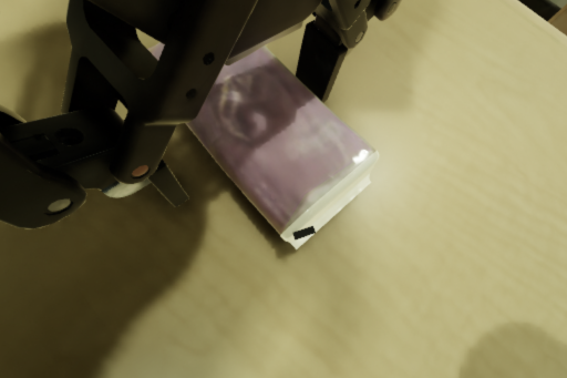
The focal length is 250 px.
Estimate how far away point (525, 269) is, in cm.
14.3
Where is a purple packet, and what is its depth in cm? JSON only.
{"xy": [255, 145], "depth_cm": 11.2}
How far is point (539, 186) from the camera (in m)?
0.164
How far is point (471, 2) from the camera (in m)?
0.211
